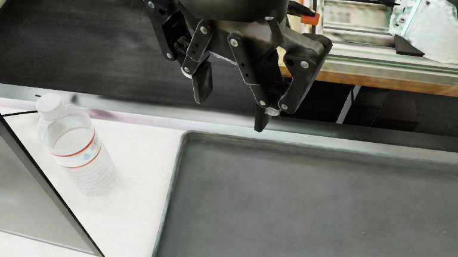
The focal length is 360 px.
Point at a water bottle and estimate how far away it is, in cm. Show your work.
Location: (72, 146)
Edge pixels: (57, 162), (96, 130)
Span in pixels = √((96 − 57)² + (162 − 130)²) = 50 px
Actual span ≈ 6.0 cm
Distance from the camera = focal length × actual span ÷ span in pixels = 360 × 6.0 ÷ 50 = 43.2 cm
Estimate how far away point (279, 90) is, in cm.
27.4
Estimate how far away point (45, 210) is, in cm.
29.8
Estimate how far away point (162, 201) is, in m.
0.530
